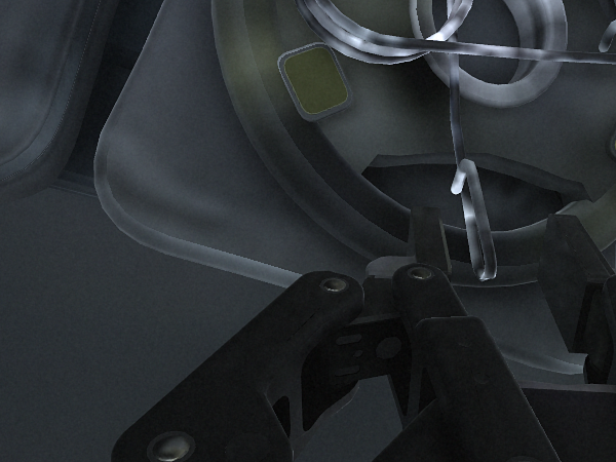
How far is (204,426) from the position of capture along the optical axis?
8.9cm

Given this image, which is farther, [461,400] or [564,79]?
[564,79]

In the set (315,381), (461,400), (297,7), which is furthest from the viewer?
(297,7)

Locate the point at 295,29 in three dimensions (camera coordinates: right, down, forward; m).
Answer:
(-0.004, -0.069, 0.205)

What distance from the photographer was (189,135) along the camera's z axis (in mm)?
216

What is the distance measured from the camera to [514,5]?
24.6cm

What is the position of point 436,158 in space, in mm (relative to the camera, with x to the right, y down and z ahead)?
(48, -27, 219)

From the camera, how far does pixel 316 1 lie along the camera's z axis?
0.608 ft

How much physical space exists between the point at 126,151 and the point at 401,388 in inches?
5.16

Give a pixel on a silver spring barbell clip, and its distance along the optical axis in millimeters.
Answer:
(462, 2), 196 millimeters

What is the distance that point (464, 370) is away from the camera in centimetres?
9.1

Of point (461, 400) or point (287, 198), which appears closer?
point (461, 400)

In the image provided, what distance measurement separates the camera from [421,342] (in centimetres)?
10.3

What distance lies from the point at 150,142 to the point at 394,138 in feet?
0.277

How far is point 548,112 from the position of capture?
0.229m

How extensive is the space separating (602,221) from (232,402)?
0.189 m

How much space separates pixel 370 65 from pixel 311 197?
0.053 m

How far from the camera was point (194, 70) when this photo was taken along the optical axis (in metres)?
0.218
